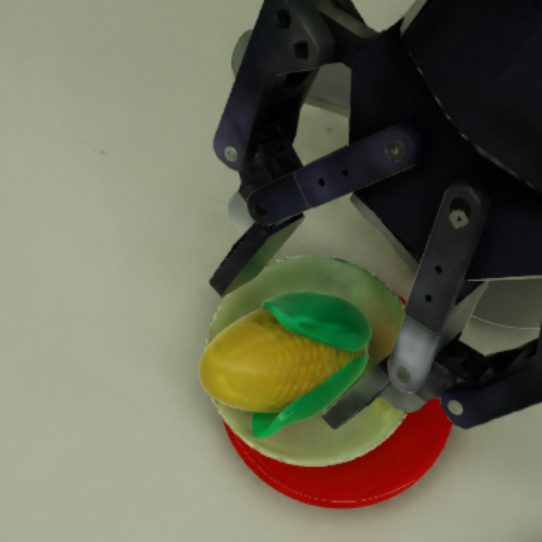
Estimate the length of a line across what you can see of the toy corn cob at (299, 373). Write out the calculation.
Real span ≈ 4.5 cm
Edge pixels: (254, 311), (325, 407)
Span in pixels = √((325 − 254)² + (407 − 311)²) = 119 px
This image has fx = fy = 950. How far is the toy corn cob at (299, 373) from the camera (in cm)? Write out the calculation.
Distance from the camera = focal length × real span ÷ span in pixels = 950 × 4.5 ÷ 119 = 35.9 cm
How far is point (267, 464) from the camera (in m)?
0.371
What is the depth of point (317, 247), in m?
0.416
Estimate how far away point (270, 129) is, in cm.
30.2
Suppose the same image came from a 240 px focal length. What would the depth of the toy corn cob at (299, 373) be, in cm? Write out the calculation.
Distance from the camera = focal length × real span ÷ span in pixels = 240 × 4.5 ÷ 119 = 9.1 cm
